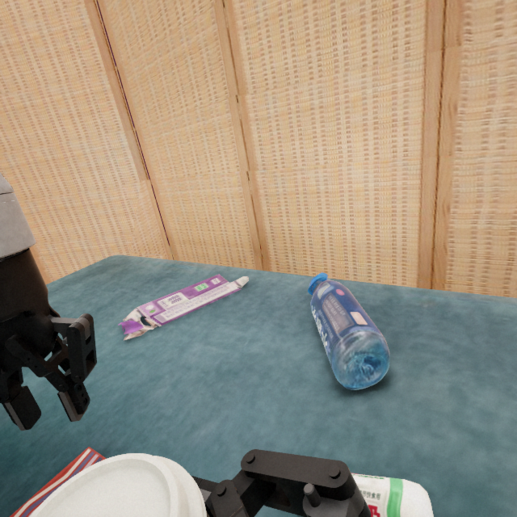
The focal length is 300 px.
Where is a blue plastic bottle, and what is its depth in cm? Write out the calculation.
Position in the image: (338, 326)
Edges: (322, 341), (373, 323)
Size in pixels = √((373 − 322)² + (341 − 323)²) = 54 px
Physical size ≈ 7.4 cm
Distance = focal length × physical size / size in pixels = 300 × 7.4 / 54 = 41.1 cm
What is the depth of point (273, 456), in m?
0.151
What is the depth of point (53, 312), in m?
0.275
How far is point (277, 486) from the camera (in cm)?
15.7
